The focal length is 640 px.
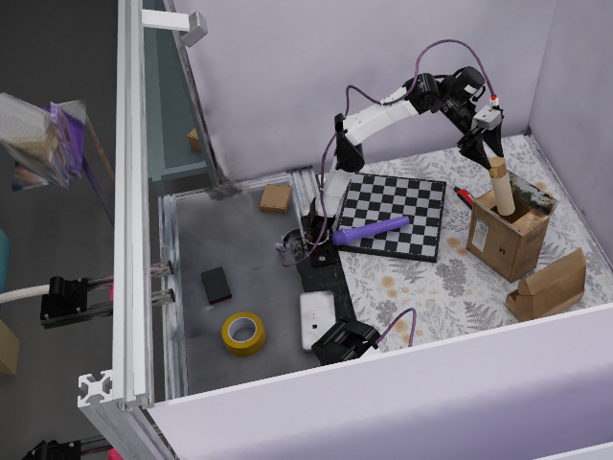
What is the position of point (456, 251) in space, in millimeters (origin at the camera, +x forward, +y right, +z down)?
(1851, 437, 63)

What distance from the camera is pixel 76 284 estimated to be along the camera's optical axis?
1.85 metres

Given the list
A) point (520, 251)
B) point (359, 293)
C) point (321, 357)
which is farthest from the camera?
point (359, 293)

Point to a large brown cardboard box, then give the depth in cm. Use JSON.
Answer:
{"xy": [514, 247], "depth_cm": 165.5}

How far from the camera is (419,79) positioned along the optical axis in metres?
1.49

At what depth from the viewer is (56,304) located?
5.874 feet

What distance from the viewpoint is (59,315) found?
5.885ft

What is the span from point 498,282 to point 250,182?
86.1cm

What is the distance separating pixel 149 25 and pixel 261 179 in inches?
46.52

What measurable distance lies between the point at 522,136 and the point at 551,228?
397mm

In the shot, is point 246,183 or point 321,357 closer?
point 321,357

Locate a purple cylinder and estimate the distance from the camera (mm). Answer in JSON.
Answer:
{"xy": [364, 231], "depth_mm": 1857}

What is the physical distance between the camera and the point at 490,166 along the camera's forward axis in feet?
5.06

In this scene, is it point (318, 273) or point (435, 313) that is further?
point (318, 273)

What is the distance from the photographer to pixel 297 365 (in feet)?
5.48

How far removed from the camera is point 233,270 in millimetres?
1884

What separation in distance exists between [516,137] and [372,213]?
592 millimetres

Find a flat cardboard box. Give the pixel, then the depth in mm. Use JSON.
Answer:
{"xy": [276, 195], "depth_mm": 2023}

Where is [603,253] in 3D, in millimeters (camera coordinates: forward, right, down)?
(1819, 852, 67)

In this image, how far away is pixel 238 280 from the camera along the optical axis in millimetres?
1861
